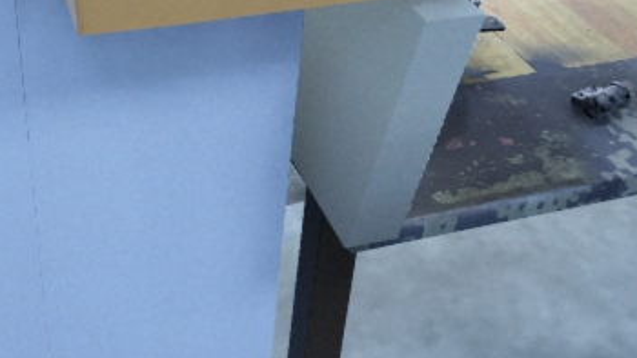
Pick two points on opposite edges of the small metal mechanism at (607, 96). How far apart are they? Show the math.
True size ≈ 4.3 cm
Edge pixels: (580, 107), (627, 89)
Size in pixels = √((627 - 580)² + (107 - 89)²) = 50 px
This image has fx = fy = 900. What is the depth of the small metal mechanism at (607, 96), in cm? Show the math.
Depth = focal length · true size / size in pixels = 900 · 4.3 / 50 = 77.4 cm
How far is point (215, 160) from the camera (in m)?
0.614
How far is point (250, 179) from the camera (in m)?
0.632
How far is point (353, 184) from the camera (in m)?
0.598
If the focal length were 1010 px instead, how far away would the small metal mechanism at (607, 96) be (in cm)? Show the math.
Depth = focal length · true size / size in pixels = 1010 · 4.3 / 50 = 86.9 cm
